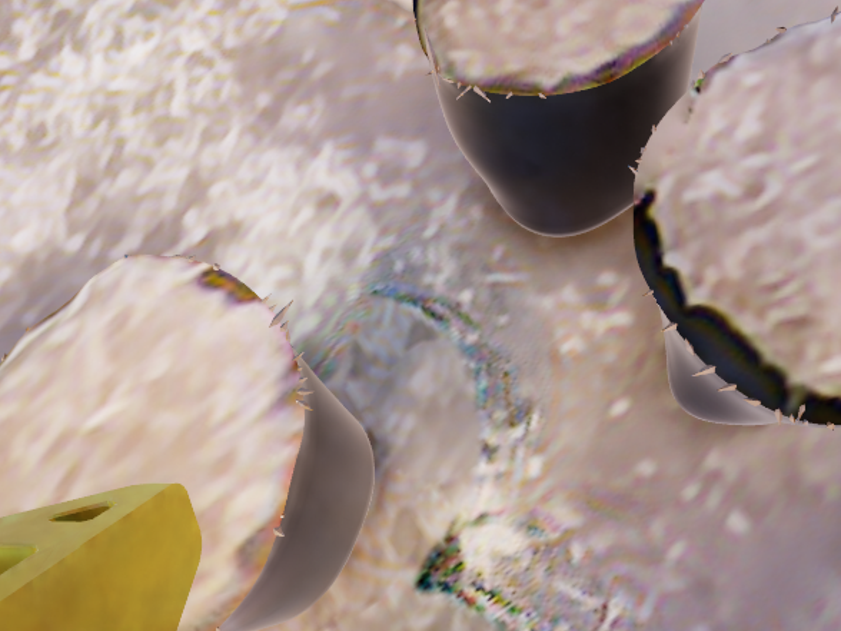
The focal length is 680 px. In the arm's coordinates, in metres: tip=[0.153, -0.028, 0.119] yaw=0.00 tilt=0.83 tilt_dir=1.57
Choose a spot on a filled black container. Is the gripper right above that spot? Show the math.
Filled black container: at (774, 275)
Going straight down, the gripper lands at: (513, 531)
Gap right in the image ≈ 0.062 m
Gap up in the image ≈ 0.057 m
Image right, in the arm's axes = (cos(yaw), sin(yaw)) = (cos(0.00), sin(0.00)) = (1.000, 0.000)
Image up, in the arm's axes = (-sin(yaw), cos(yaw)) = (0.000, 1.000)
Move = gap right × image right + gap up × image up = 0.062 × (1.000, 0.000) + 0.057 × (0.000, 1.000) = (0.062, 0.057) m
Target = tip + move = (0.153, -0.028) + (0.062, 0.057) = (0.215, 0.029) m
Distance to move = √(0.062² + 0.057²) = 0.084 m
Lined up (within 0.02 m)? 0.084 ≥ 0.02, so no
